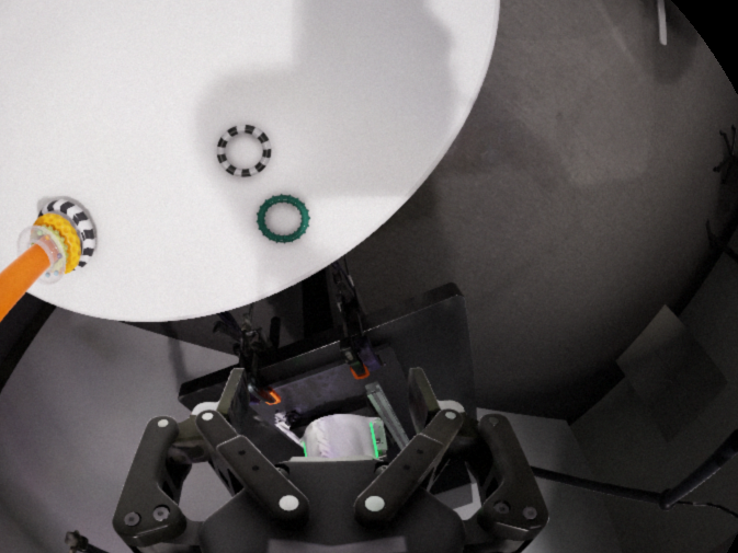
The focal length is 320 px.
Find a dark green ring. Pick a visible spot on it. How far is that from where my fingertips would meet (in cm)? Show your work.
Where the fingertips would meet: at (326, 370), depth ≈ 18.3 cm
Dark green ring: at (297, 232), depth ≈ 38.0 cm
Ahead = object depth - fingertip depth = 38.0 - 18.3 = 19.7 cm
Right of the fingertips ≈ -3.2 cm
Down from the fingertips ≈ -13.0 cm
Total distance = √(ahead² + right² + down²) = √(19.7² + (-3.2)² + (-13.0)²) = 23.8 cm
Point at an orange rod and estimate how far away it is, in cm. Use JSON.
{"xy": [34, 265], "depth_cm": 26.4}
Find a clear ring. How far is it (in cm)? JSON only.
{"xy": [54, 276], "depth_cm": 30.1}
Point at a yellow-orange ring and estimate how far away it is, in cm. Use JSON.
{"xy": [63, 226], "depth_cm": 30.0}
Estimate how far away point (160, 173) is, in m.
0.322
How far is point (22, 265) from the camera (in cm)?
24.7
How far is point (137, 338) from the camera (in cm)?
178.2
